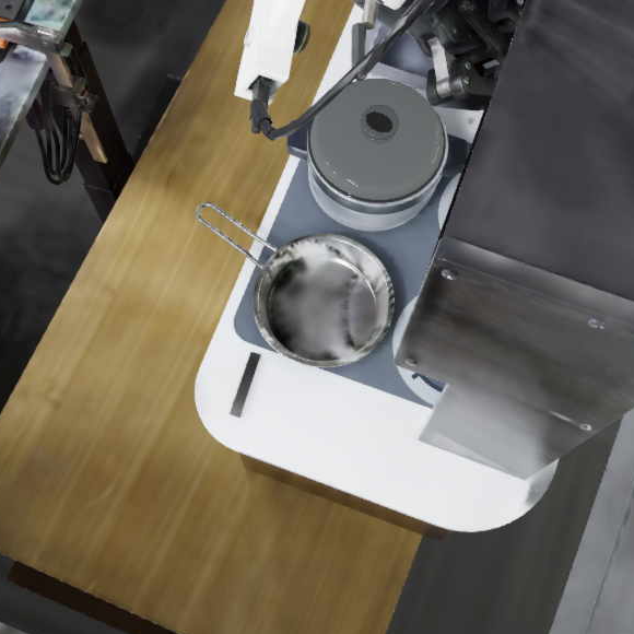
Can you tell me whether point [460, 107] or the dark grey pot lid located at [403, 148] is closer to the camera?
point [460, 107]
Can you tell me whether the dark grey strip located at [241, 390] or point [4, 144] is closer to the camera?
dark grey strip located at [241, 390]
Can you tell me whether point [280, 37] or point [375, 72] is closer to the camera?
point [280, 37]
Can you tell me whether point [501, 60] or point [353, 314] is closer to the camera?
point [501, 60]
Tell me how far into the scene the silver frying pan located at [304, 293] sits, measured from the camera. In mm, please. Leave out the unit.
832
Depth of point [308, 359] from the viewer in mm? Leave out the unit.
809
Quick check: how far is the dark grey pot lid located at [403, 148] from the silver frying pan located at [304, 293] in mm? Leave out the unit.
154
